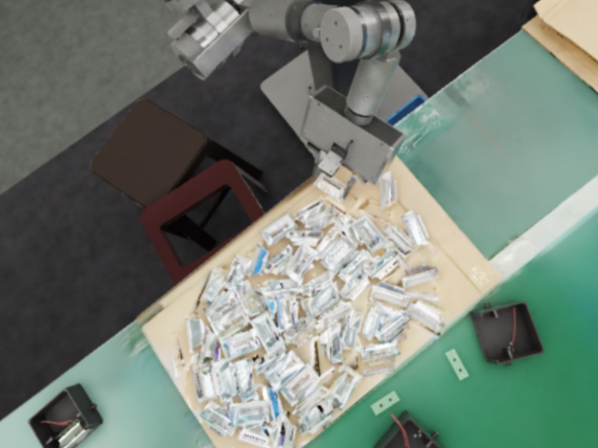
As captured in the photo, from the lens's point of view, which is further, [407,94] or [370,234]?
[407,94]

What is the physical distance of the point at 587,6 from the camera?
690 millimetres

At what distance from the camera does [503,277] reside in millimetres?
674

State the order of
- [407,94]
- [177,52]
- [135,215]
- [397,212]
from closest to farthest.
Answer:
[177,52] < [397,212] < [407,94] < [135,215]

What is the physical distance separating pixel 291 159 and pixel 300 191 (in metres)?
0.82

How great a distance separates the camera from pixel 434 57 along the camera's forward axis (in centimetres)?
153.3

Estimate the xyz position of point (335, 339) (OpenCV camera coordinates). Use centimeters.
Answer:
(6.5, 19.5, 68.6)

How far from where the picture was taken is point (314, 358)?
2.263 ft

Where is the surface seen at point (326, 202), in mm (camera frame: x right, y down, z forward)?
(54, -43, 732)

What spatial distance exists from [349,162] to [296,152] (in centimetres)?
94.9

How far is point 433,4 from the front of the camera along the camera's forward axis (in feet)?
5.16

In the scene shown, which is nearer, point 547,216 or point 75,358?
point 547,216

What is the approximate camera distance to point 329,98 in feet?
1.93

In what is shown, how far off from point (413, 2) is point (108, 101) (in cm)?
136.0

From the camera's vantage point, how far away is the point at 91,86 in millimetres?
1722

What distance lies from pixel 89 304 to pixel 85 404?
0.94m

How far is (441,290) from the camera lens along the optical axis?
2.226 ft
